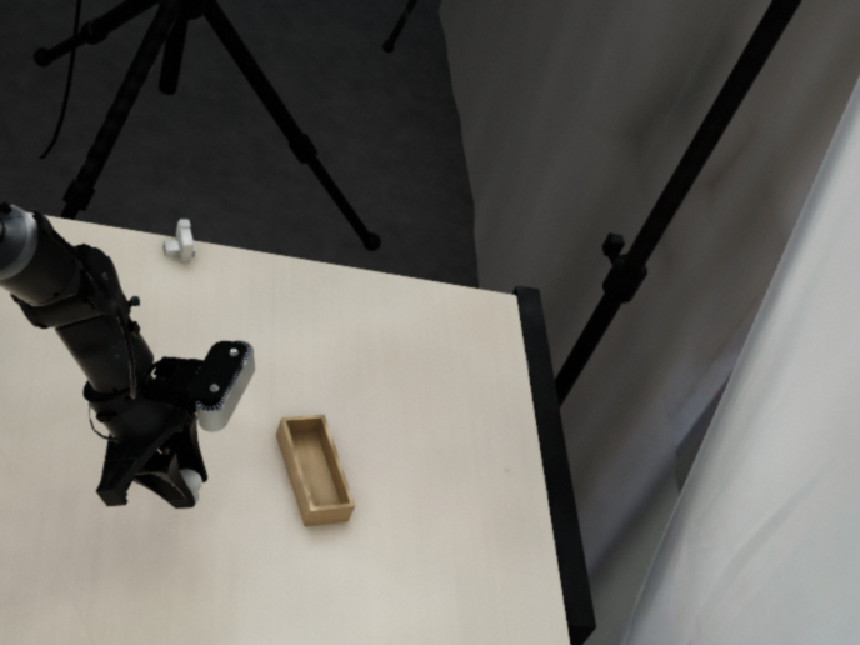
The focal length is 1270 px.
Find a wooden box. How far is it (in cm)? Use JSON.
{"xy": [328, 495], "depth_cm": 129.1}
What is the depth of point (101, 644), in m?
1.125
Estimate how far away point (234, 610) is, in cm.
118.7
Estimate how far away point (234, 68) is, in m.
2.829
